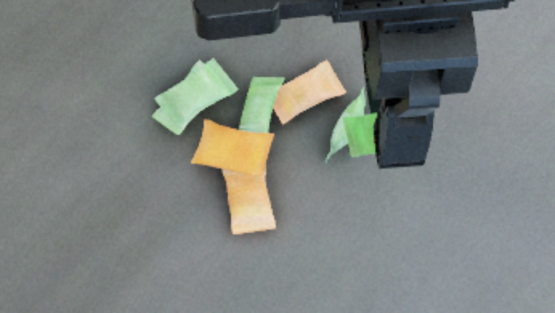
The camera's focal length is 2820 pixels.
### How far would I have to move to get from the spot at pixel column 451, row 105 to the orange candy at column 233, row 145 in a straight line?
0.5 feet.

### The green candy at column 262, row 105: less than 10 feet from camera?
Yes.

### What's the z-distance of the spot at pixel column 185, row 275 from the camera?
5.7 feet.

